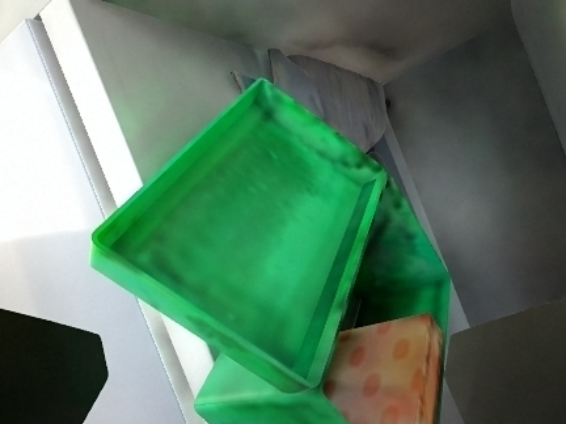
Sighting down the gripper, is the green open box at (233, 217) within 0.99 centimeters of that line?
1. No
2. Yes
1.
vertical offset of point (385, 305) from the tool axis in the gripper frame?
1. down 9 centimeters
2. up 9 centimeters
1.
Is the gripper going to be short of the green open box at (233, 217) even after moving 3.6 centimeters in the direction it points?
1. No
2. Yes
2.
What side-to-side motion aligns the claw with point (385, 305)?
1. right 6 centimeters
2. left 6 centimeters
1.
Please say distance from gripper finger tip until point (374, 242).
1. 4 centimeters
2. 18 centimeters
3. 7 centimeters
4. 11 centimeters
2.
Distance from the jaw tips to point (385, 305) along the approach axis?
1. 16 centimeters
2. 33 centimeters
1.
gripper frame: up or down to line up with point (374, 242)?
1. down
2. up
1.
